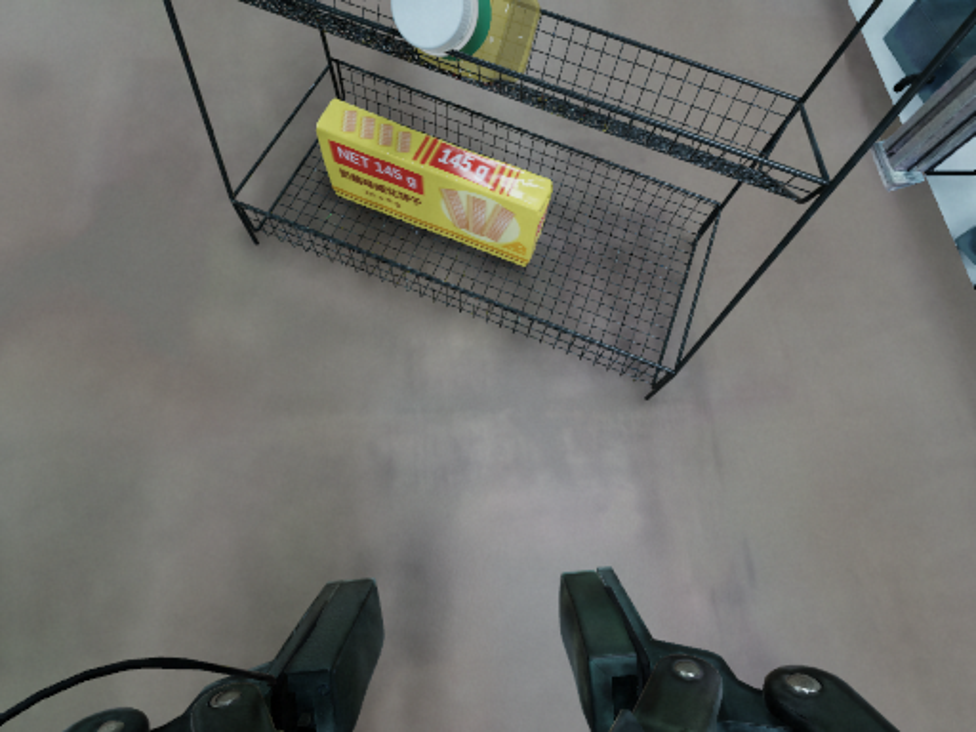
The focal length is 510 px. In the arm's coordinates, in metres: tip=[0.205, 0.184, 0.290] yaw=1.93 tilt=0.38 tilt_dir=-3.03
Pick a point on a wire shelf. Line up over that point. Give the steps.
Wire shelf: at (935, 63)
Where the gripper would land: (457, 571)
Gap right in the image ≈ 0.194 m
Gap up in the image ≈ 0.188 m
Image right, in the arm's axes = (cos(yaw), sin(yaw)) = (cos(1.93), sin(1.93)) = (-0.352, 0.936)
Image up, in the arm's axes = (-sin(yaw), cos(yaw)) = (-0.936, -0.352)
Move = gap right × image right + gap up × image up = 0.194 × (-0.352, 0.936) + 0.188 × (-0.936, -0.352) = (-0.244, 0.115) m
New position = tip + move = (0.205, 0.184) + (-0.244, 0.115) = (-0.039, 0.299) m
Distance to move = √((-0.244)² + 0.115²) = 0.270 m
Lined up already (within 0.02 m)? 0.270 ≥ 0.02, so no
